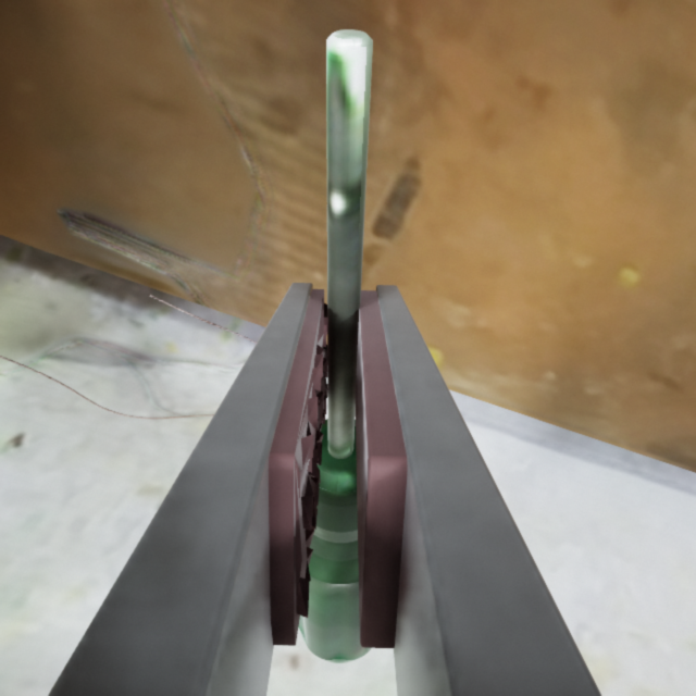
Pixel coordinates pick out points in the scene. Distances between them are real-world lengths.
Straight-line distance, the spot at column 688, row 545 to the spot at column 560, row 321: 27.0 cm.
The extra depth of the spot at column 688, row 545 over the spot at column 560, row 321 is 15.7 cm.
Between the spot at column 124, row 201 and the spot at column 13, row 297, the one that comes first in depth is the spot at column 124, row 201.
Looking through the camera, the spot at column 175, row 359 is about 33.2 cm away.
